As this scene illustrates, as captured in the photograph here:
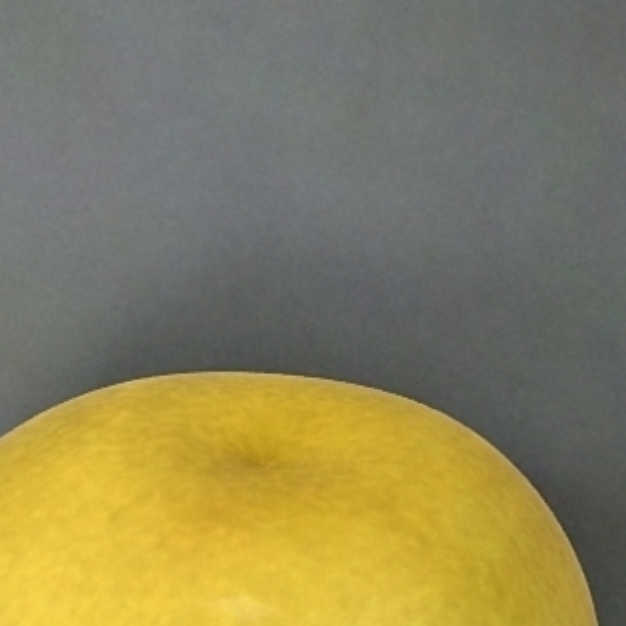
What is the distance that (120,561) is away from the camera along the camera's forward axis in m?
0.129

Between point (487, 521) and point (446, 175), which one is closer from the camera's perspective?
point (487, 521)

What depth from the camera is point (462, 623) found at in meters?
0.127

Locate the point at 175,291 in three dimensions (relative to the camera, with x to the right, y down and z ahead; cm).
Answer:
(-1.8, -0.3, 19.9)

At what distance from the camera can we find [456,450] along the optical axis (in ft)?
0.478

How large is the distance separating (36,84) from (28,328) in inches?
1.26

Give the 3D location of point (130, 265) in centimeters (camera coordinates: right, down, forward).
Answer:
(-2.4, -0.6, 20.0)

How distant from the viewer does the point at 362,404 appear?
0.151 m

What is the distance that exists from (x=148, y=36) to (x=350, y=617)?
100 mm

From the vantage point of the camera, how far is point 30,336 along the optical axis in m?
0.203

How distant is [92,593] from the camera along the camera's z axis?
12.7 cm

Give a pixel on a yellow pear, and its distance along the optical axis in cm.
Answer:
(241, 601), 12.4 cm

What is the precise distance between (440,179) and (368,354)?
0.078 ft

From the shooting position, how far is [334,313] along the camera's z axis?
0.643 ft

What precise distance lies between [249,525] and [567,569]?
3.4 centimetres

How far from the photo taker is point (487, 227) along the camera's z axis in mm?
193

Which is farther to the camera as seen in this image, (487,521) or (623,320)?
(623,320)
